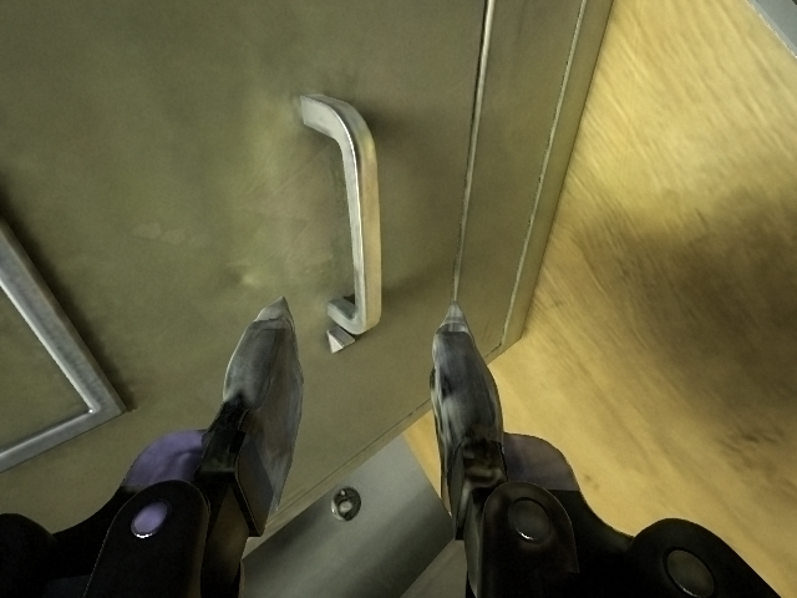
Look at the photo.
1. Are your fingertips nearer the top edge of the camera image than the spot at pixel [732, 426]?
yes
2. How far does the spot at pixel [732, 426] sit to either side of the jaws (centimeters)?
25.3 centimetres to the right
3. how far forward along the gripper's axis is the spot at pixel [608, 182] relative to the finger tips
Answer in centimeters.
19.4 centimetres
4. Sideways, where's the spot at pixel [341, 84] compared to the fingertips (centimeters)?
1.3 centimetres to the left
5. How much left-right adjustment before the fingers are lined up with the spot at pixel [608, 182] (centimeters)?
16.1 centimetres to the right
